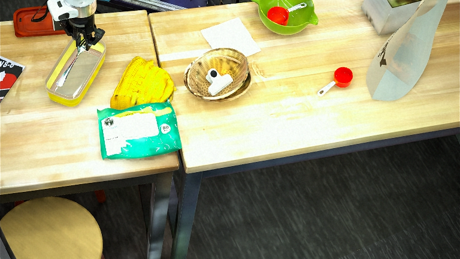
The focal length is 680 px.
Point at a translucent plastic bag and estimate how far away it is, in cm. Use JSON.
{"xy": [406, 61], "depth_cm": 202.5}
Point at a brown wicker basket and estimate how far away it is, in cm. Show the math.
Position in the image: (198, 65)
Opposite edges: (189, 87), (247, 58)
Size in pixels = √((247 - 189)² + (87 - 58)²) = 65 px
Real size ≈ 20.9 cm
Distance from the camera = focal length · real size / size in pixels = 680 · 20.9 / 65 = 218.6 cm
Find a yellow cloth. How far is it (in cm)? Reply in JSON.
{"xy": [136, 81], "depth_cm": 206.5}
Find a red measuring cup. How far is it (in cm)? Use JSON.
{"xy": [278, 16], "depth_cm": 230.9}
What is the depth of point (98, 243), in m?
2.13
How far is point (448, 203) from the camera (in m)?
3.16
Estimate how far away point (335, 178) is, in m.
3.16
